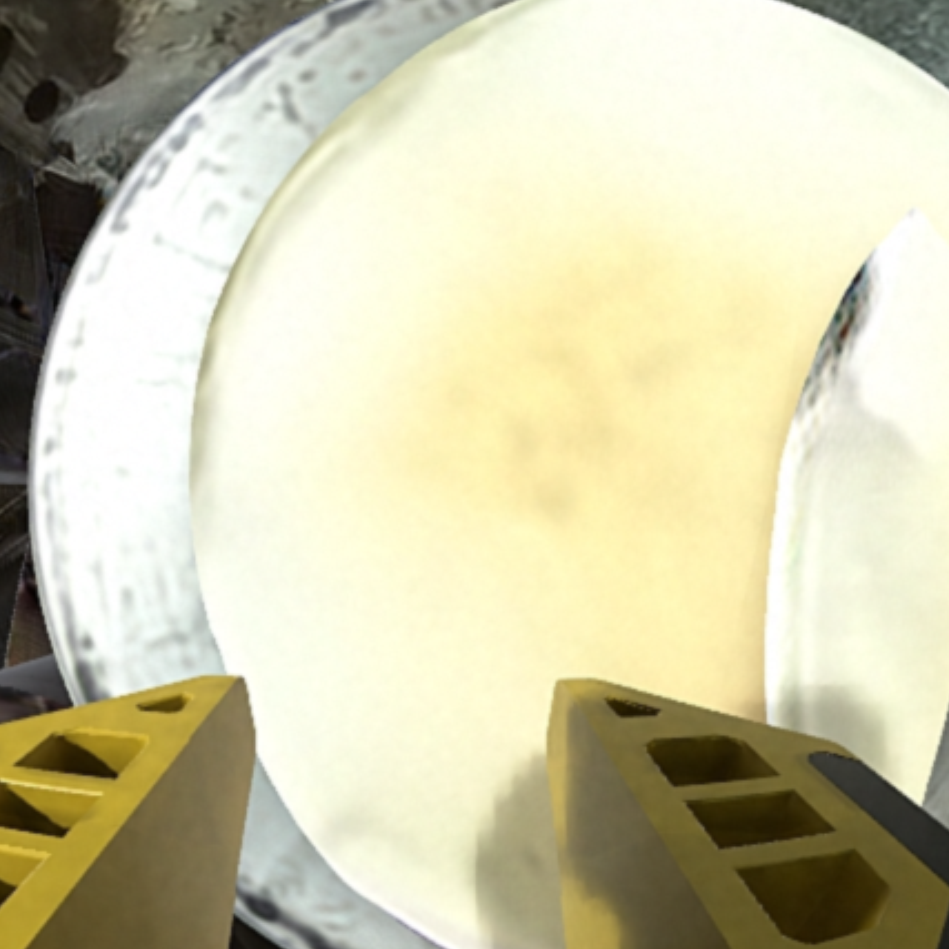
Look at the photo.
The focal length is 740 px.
required lateral move for the spot at pixel (x=585, y=152):
Right.
distance from fingertips to the spot at pixel (x=143, y=634):
15.0cm.
fingertip plane to the spot at pixel (x=585, y=152):
17.6cm.
